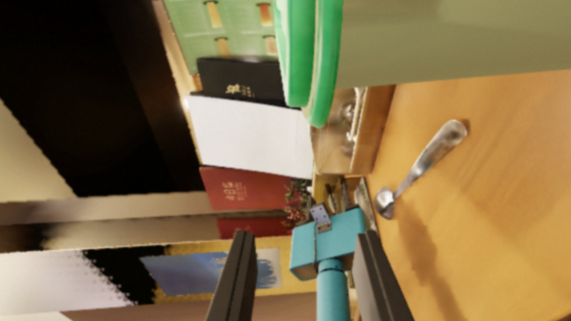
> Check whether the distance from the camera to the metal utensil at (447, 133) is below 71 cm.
Yes
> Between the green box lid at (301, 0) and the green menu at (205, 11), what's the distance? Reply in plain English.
My estimate is 75.5 cm.
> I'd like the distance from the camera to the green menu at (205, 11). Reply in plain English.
Its depth is about 72.0 cm.
